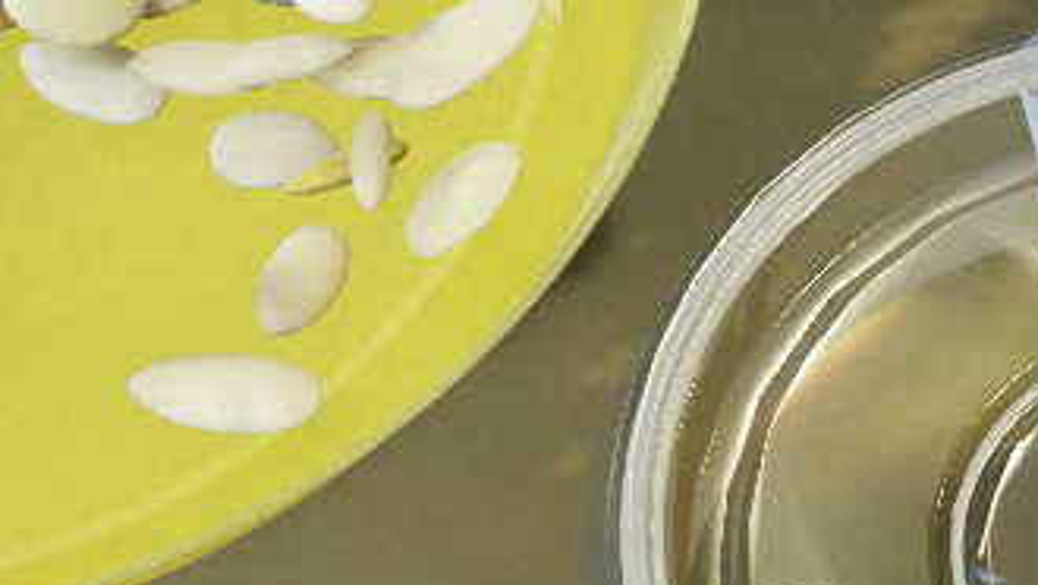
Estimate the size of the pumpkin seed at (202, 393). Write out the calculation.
Real size ≈ 1.9 cm
Edge pixels: (129, 393), (323, 393)
Size in the image = 323 - 129 = 194 px
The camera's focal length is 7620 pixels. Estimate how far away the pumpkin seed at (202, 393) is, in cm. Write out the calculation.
Distance = focal length * real size / size in the image = 7620 * 1.9 / 194 = 74.6 cm
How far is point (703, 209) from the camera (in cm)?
76.6
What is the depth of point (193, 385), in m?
0.749
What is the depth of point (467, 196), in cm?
75.4
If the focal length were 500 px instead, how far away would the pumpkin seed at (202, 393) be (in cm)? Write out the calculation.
Distance = focal length * real size / size in the image = 500 * 1.9 / 194 = 4.9 cm
